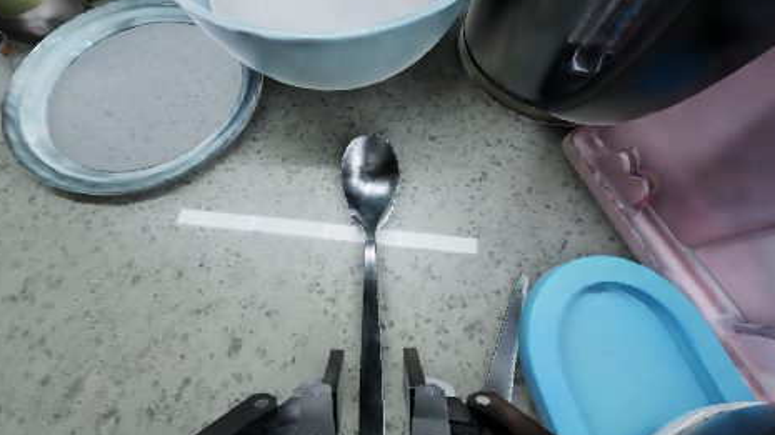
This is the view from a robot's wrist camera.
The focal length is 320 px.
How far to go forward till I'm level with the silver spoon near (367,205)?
5 cm

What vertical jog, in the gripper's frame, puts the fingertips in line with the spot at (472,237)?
Up by 6 cm

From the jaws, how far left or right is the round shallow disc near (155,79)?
Left by 18 cm

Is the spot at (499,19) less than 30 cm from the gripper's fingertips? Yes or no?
Yes

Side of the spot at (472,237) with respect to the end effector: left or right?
Right

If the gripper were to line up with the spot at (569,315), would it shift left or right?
Right

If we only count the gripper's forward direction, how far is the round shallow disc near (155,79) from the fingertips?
9 cm

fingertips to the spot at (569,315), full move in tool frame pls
Right by 11 cm, up by 2 cm and forward by 2 cm

